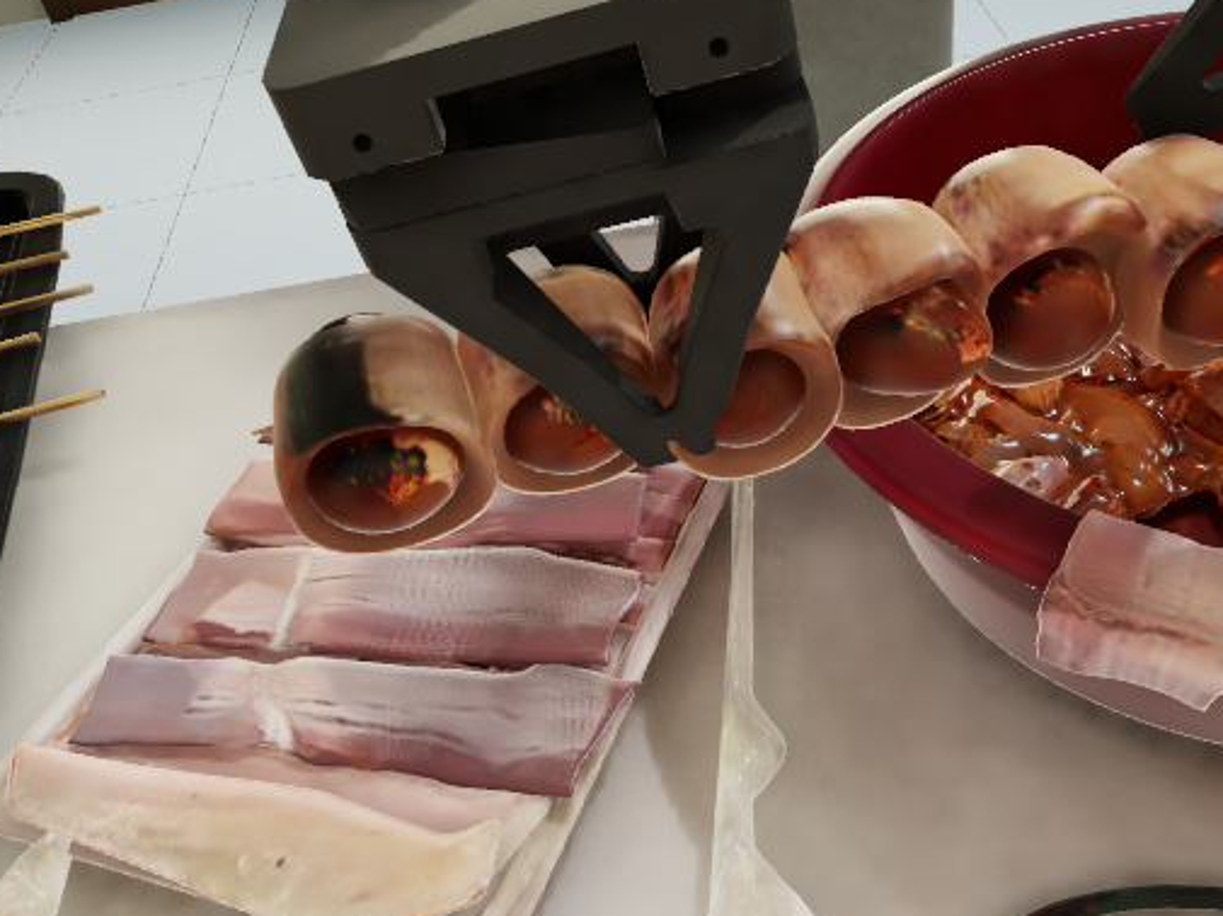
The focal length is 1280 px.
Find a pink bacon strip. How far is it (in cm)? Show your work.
Position in the image: (1202, 609)
Edges: (1134, 683), (1177, 535)
Apparent span = sqrt((1177 - 1134)^2 + (683 - 535)^2) = 154 px
Physical span ≈ 3.3 cm
Depth = focal length * physical span / apparent span = 1280 * 3.3 / 154 = 27.4 cm
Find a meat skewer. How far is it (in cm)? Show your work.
Position in the image: (1187, 255)
Edges: (994, 153), (1049, 380)
Apparent span = sqrt((1049 - 994)^2 + (380 - 153)^2) = 234 px
Physical span ≈ 4.5 cm
Depth = focal length * physical span / apparent span = 1280 * 4.5 / 234 = 24.6 cm
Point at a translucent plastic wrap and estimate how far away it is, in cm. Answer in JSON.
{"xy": [751, 907], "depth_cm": 30.0}
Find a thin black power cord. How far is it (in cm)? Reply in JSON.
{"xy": [1197, 897], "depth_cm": 31.2}
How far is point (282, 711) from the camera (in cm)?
36.8
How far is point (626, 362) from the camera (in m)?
0.23
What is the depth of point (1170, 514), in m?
0.41
